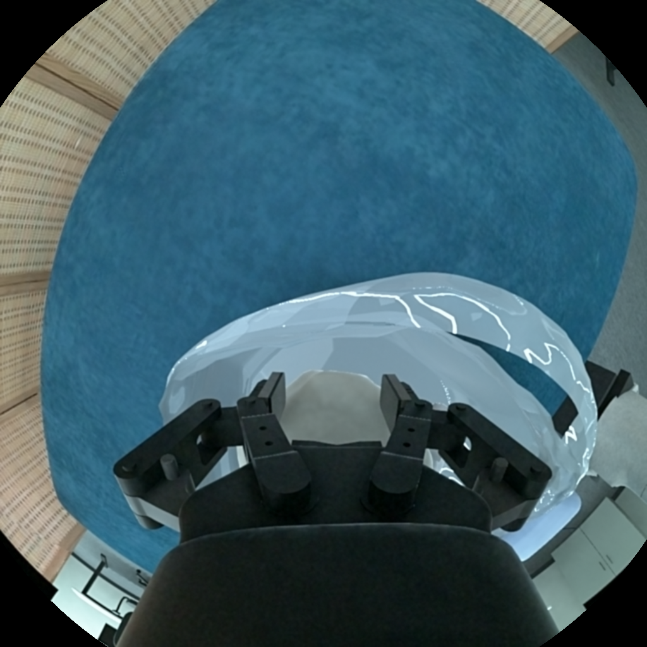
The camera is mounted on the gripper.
In this image, the depth of point 475,424 is roughly 0.088 metres.
In this image, the depth of point 256,98 is roughly 0.190 metres.
In this image, the depth of point 218,127 is roughly 0.197 metres.
In this image, the depth of point 552,128 is roughly 0.178 metres.
In this image, the depth of point 317,237 is roughly 0.219 metres.
In this image, the depth of point 361,474 is roughly 0.068 metres.
As the crow flies, point 475,424 to point 317,237 is 0.184 metres.
Measured from the camera, point 405,426 is 0.083 metres away.
